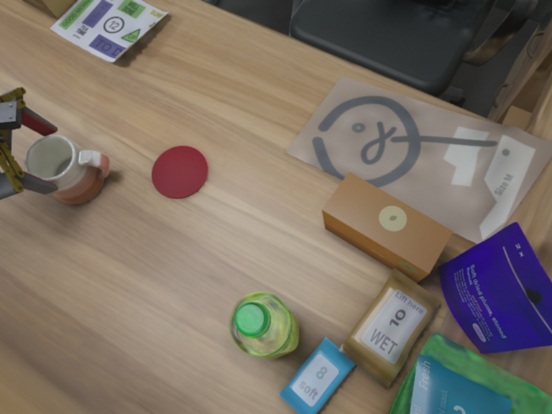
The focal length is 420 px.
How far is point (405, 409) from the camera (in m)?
0.50
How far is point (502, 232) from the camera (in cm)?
42.4
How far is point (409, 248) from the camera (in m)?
0.51
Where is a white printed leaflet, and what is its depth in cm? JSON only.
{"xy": [89, 31], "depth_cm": 75.9}
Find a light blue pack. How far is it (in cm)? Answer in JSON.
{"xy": [334, 369], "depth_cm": 52.4}
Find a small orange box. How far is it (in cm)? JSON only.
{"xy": [399, 234], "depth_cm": 51.4}
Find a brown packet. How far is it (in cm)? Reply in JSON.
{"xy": [396, 310], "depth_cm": 52.9}
